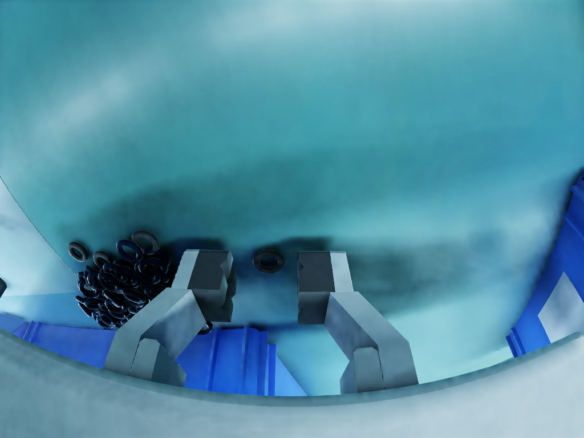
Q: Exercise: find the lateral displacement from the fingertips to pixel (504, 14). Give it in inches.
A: Right by 2.6 in.
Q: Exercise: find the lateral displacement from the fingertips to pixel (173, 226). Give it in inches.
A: Left by 1.3 in.
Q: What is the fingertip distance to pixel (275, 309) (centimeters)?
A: 3.9 cm.
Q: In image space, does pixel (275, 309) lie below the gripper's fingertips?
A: Yes.
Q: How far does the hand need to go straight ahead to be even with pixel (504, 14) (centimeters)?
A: 0.7 cm.
